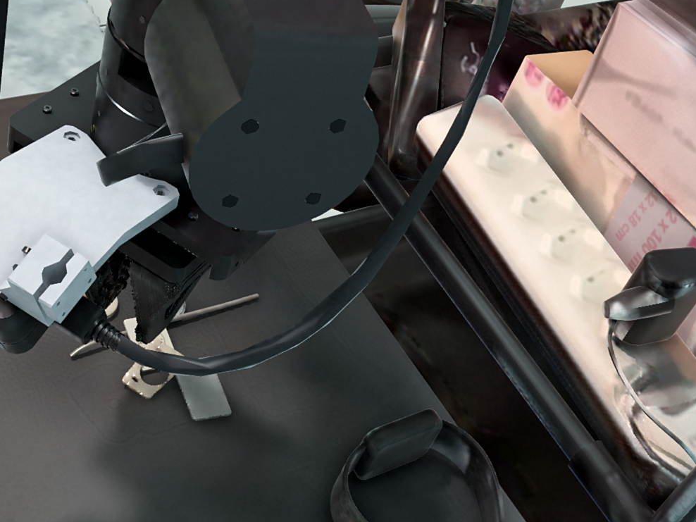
(1) 81 cm — is the black charger @ [654, 303] closer than that to the camera? Reply YES or NO.
Solution: YES
(2) What is the direct line distance between the beige plate @ [148, 392] and the smartwatch @ [474, 464]? Tell me briefly.
Solution: About 15.6 cm.
(3) Has point [349, 392] got more than 100 cm of space between it and the camera? Reply YES or NO.
Solution: NO
(4) How far is the thin metal rod @ [215, 307] from where the picture was taken? Tell me briefly.
Solution: That's 59.4 cm.
(5) How far is the beige plate @ [148, 392] from me, looking through this camera? Tell me briefly.
Solution: Somewhere near 55.0 cm.
